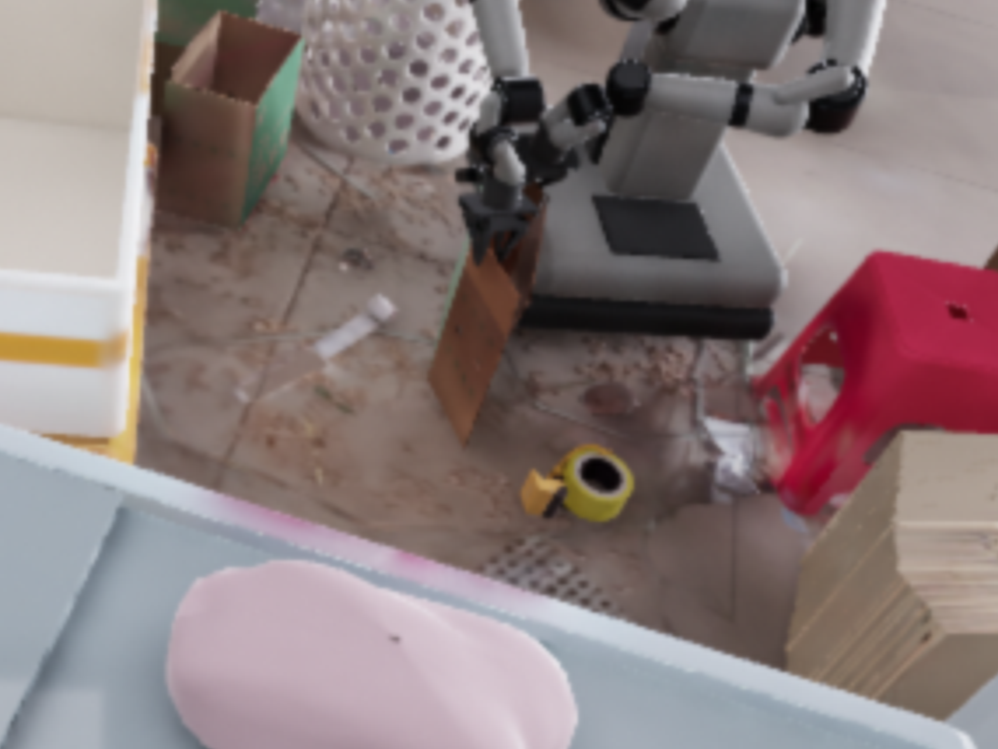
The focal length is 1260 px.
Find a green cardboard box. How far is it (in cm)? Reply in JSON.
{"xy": [197, 145], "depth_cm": 217.3}
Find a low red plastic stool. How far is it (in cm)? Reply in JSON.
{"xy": [915, 341], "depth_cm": 186.9}
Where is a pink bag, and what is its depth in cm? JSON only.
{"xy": [288, 673], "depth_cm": 76.6}
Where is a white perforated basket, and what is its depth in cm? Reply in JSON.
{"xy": [383, 103], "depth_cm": 262.3}
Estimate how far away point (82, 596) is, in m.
0.895
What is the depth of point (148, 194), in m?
1.723
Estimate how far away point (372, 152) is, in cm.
248.4
